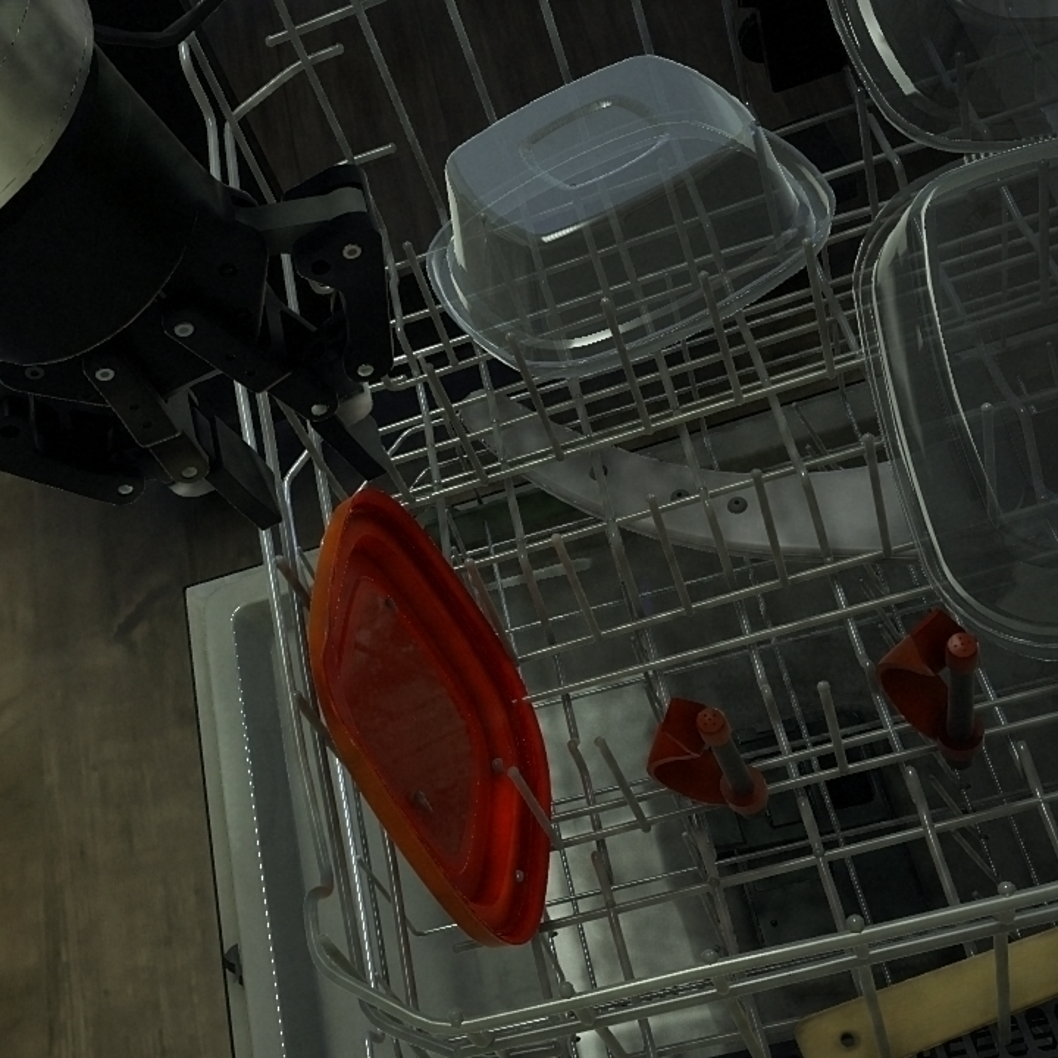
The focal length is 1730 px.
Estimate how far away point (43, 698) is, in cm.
150.6
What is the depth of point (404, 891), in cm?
110.7
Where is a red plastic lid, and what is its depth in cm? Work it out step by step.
Pixel: (434, 720)
Edge pixels: (324, 537), (543, 909)
Apparent span = sqrt((543 - 324)**2 + (909 - 537)**2) = 432 px
Physical span ~ 17.4 cm
Depth = focal length * physical span / apparent span = 1730 * 17.4 / 432 = 69.7 cm
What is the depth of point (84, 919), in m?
1.378
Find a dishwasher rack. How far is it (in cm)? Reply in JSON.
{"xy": [751, 516], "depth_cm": 78.6}
